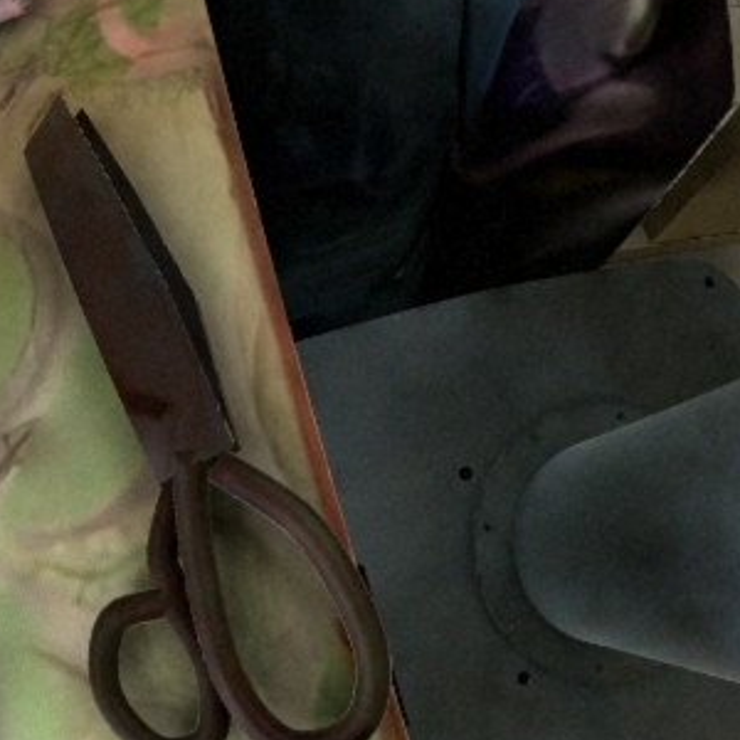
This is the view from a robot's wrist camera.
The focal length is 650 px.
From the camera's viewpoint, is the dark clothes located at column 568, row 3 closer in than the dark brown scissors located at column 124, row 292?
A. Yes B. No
B.
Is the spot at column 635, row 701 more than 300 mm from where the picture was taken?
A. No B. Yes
B.
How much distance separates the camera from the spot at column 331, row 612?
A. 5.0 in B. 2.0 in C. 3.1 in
A.
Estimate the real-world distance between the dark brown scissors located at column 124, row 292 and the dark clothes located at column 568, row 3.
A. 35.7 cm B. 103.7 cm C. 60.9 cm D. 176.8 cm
A.
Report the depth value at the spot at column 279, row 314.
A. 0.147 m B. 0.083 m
A.
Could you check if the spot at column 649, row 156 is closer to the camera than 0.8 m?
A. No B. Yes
B.
